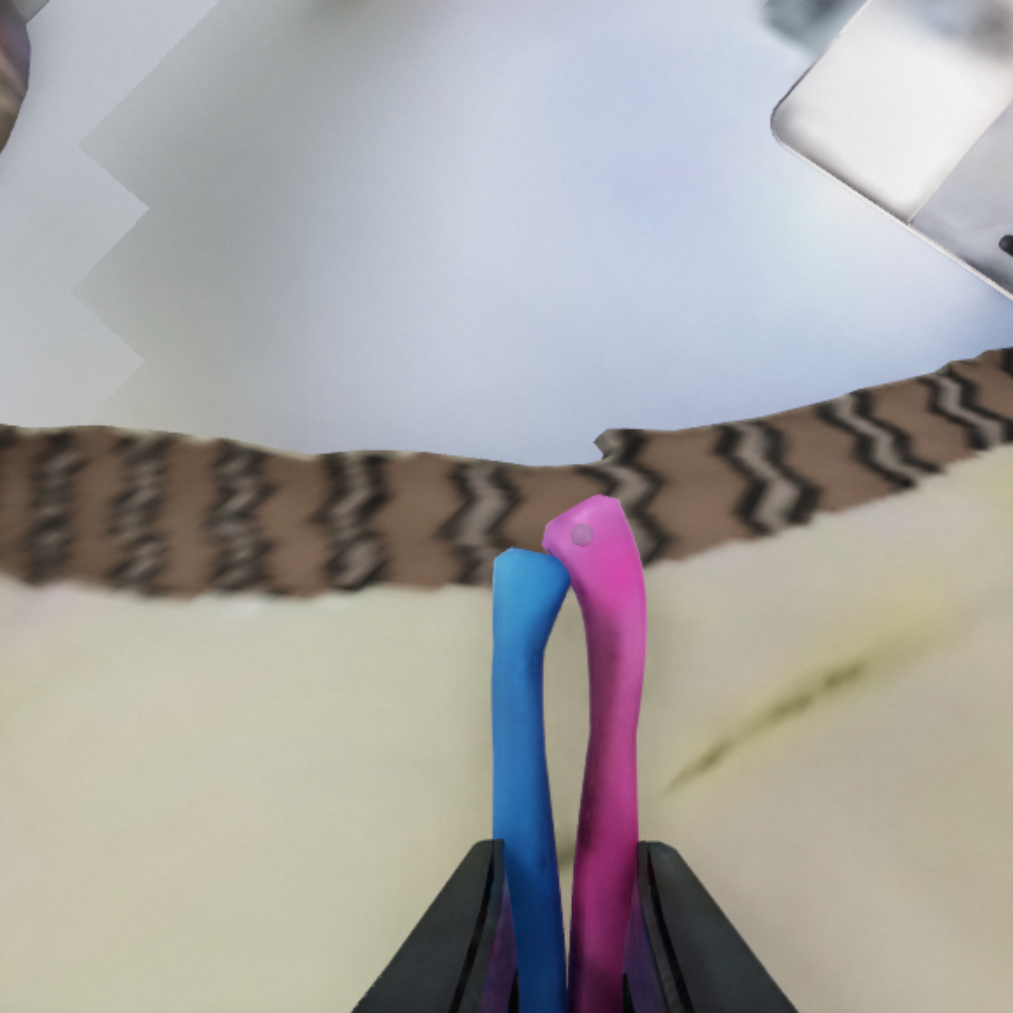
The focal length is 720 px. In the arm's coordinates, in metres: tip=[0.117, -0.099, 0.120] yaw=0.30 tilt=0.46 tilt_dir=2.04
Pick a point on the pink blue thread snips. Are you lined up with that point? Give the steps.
Pink blue thread snips: at (611, 605)
Going straight down, the gripper lands at: (582, 813)
Gap right in the picture ≈ 0.005 m
Gap up in the picture ≈ 0.032 m
Picture right, in the arm's axes = (cos(yaw), sin(yaw)) = (cos(0.30), sin(0.30)) = (0.955, 0.296)
Picture up, in the arm's axes = (-sin(yaw), cos(yaw)) = (-0.296, 0.955)
Move = gap right × picture right + gap up × picture up = 0.005 × (0.955, 0.296) + 0.032 × (-0.296, 0.955) = (-0.005, 0.032) m
Goal = tip + move = (0.117, -0.099) + (-0.005, 0.032) = (0.112, -0.067) m
Distance to move = √((-0.005)² + 0.032²) = 0.032 m
Lined up (within 0.02 m)? 0.032 ≥ 0.02, so no
